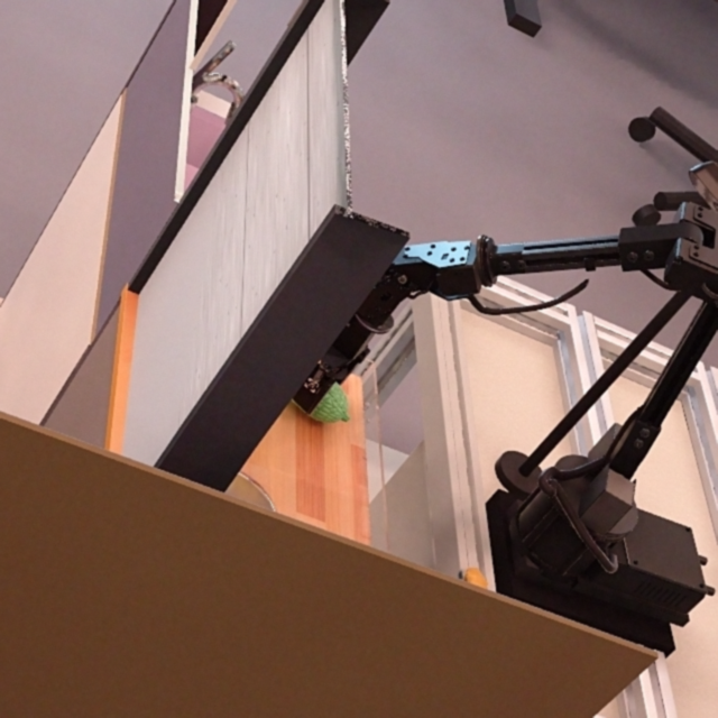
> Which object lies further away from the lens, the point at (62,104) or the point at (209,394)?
the point at (62,104)
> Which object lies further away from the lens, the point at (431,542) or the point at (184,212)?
the point at (431,542)
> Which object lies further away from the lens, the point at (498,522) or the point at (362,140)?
the point at (362,140)
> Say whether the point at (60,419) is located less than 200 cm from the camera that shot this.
yep
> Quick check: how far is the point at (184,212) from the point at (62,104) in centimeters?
~120 cm
